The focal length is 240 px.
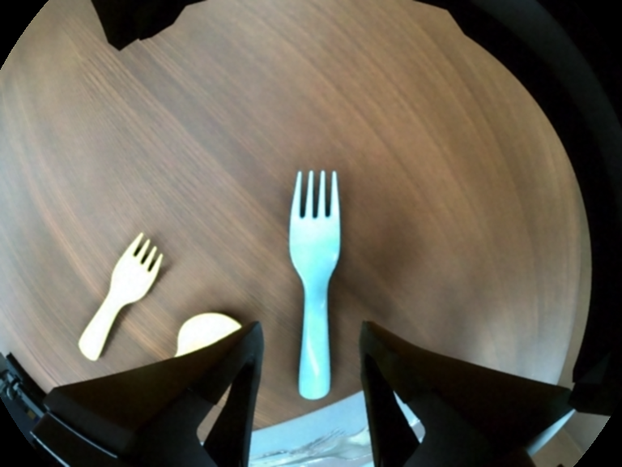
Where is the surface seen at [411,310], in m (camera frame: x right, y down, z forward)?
(0.065, 0.050, 0.144)

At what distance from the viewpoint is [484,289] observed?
14.9 centimetres

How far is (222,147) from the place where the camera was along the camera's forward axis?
107mm

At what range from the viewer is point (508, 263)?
0.15 m

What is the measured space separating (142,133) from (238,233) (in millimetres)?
77

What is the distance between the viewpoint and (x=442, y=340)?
15.7 cm

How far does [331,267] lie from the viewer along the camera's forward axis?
12.1 cm

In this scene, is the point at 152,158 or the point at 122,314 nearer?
the point at 152,158

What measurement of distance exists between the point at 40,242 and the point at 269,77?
0.687 ft

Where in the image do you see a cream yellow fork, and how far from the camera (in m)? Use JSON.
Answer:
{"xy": [122, 290], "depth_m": 0.114}

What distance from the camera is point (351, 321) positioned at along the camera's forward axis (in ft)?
0.46

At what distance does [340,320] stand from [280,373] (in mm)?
60

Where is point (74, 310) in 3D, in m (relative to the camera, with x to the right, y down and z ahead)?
(-0.190, 0.062, 0.121)

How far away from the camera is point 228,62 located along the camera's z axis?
95mm

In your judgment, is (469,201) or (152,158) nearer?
(152,158)

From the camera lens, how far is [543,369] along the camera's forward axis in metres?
0.23

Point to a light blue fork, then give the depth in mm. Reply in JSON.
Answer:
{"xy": [314, 233], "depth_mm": 119}

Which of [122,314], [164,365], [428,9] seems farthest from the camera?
[122,314]

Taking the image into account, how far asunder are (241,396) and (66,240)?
0.16m
